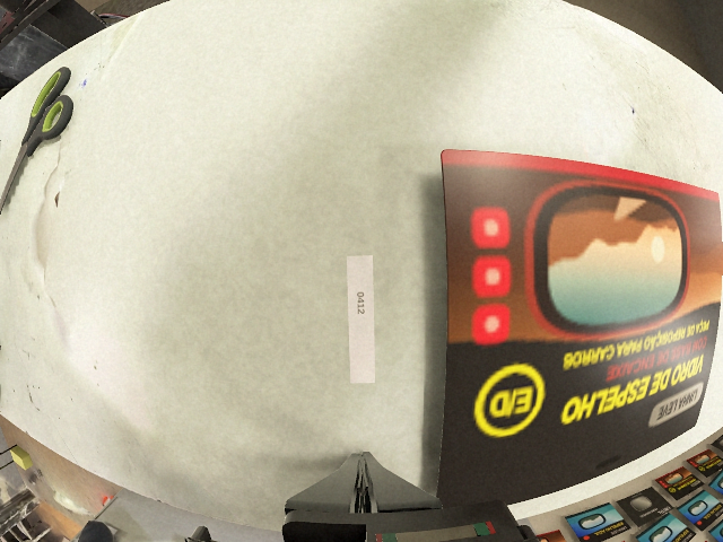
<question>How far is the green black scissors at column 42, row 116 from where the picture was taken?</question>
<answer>I'd estimate 13.8 cm.</answer>
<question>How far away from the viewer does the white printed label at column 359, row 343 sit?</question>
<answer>About 14.6 cm.</answer>
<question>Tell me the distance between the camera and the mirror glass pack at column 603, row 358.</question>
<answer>The mirror glass pack at column 603, row 358 sits about 12.7 cm away.</answer>
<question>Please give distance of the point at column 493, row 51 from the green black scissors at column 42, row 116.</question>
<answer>It's about 33.8 cm.</answer>
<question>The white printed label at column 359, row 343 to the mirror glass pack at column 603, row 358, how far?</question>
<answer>approx 13.1 cm</answer>
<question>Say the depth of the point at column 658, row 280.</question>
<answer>I'd say 12.5 cm.</answer>
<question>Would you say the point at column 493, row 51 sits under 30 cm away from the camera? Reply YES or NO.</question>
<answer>YES.</answer>
